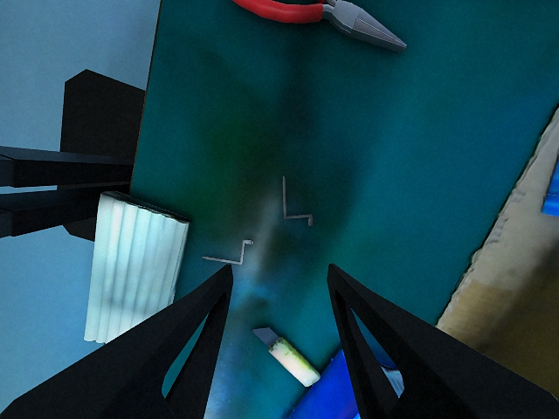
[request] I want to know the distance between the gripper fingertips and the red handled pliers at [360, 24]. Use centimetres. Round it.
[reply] I estimate 20 centimetres.
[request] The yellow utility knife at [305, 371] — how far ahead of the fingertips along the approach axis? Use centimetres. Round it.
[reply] Around 3 centimetres to go.
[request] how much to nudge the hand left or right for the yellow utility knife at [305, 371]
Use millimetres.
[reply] Probably 31 millimetres to the right.
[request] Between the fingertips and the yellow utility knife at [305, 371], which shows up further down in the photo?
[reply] The yellow utility knife at [305, 371] is further down in the photo.
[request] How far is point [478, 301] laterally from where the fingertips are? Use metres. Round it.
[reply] Probably 0.23 metres to the right.
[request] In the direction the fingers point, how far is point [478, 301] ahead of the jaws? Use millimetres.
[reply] 53 millimetres or so.
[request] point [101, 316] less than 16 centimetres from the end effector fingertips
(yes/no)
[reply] No
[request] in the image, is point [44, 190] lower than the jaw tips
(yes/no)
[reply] No.
